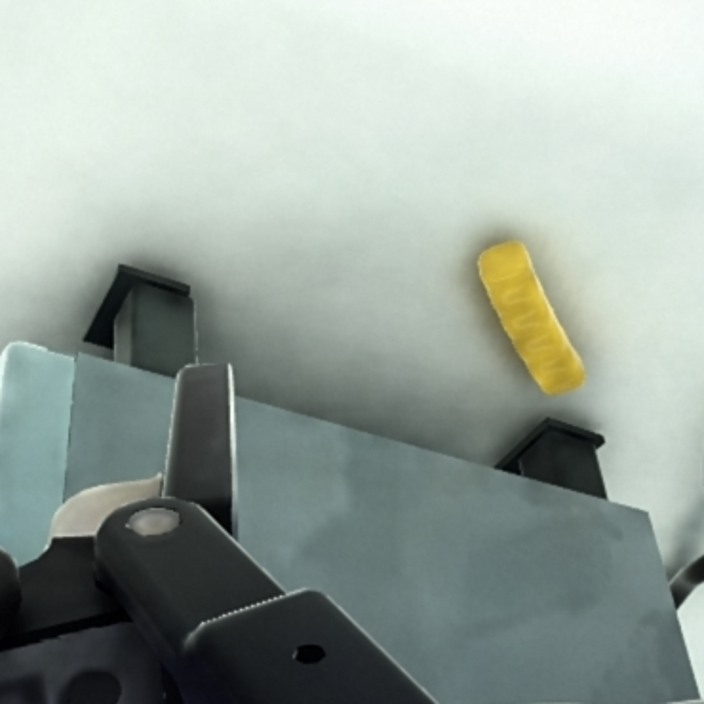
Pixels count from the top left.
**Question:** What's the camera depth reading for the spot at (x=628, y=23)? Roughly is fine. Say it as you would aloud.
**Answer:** Twenty-seven centimetres.

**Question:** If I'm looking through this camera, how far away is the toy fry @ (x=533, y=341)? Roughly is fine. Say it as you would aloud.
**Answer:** Thirty-three centimetres.

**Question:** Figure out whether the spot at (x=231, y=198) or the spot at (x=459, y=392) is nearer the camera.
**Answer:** The spot at (x=231, y=198).

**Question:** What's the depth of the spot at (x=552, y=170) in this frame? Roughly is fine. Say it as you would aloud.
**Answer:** Thirty centimetres.

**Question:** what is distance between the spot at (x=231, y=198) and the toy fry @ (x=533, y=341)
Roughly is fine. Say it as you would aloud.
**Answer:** Nine centimetres.

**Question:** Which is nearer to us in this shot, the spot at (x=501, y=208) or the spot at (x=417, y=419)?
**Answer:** The spot at (x=501, y=208).

